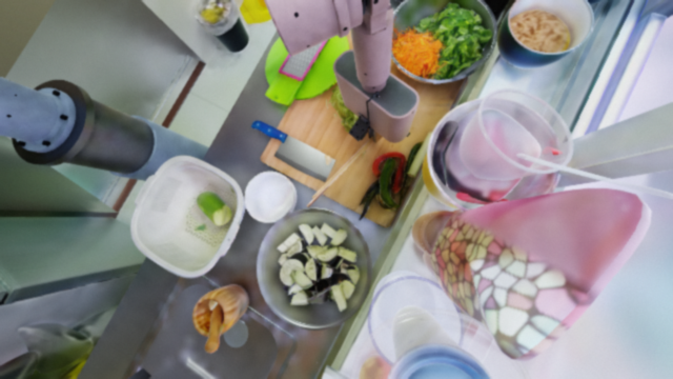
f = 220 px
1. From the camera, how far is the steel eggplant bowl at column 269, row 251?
54.0 centimeters
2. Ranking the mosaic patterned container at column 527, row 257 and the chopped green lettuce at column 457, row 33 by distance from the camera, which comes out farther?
The chopped green lettuce
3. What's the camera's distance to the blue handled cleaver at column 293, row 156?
58.9 centimeters
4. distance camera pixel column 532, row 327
14.7 centimeters
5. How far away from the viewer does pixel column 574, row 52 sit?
43.1 centimeters
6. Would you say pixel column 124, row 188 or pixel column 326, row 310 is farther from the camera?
Pixel column 124, row 188
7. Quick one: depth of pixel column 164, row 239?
57.4 centimeters
